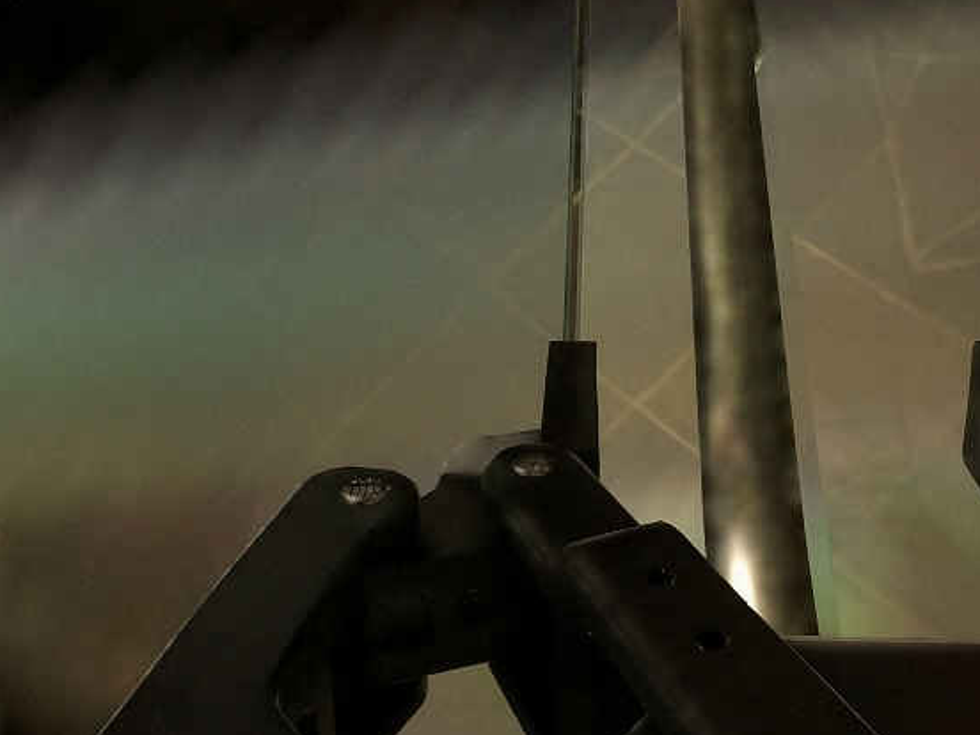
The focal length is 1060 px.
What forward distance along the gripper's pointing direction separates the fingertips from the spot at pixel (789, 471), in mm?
17

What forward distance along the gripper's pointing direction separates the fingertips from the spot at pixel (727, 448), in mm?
19

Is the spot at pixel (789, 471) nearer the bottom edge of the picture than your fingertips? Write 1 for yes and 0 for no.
1

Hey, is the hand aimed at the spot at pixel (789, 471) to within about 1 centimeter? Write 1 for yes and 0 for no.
0

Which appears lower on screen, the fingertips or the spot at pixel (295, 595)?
the spot at pixel (295, 595)

